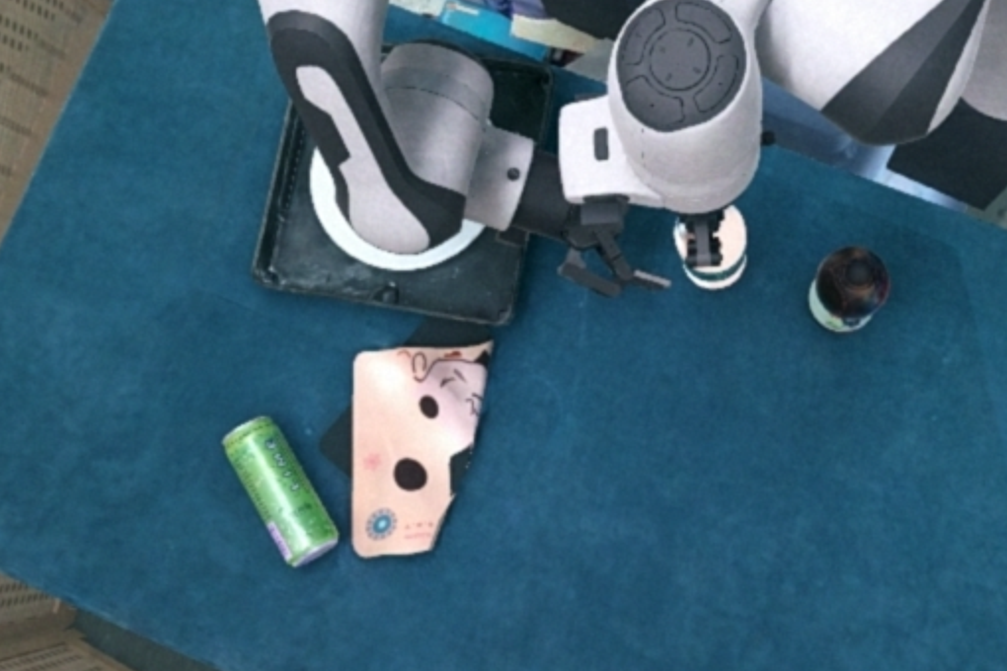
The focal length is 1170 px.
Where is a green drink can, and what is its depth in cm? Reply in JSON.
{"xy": [291, 529], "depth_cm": 114.5}
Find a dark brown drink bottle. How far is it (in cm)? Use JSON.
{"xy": [838, 306], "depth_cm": 105.2}
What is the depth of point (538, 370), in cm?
121.0
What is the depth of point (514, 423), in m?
1.20
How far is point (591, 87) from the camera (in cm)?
125.5
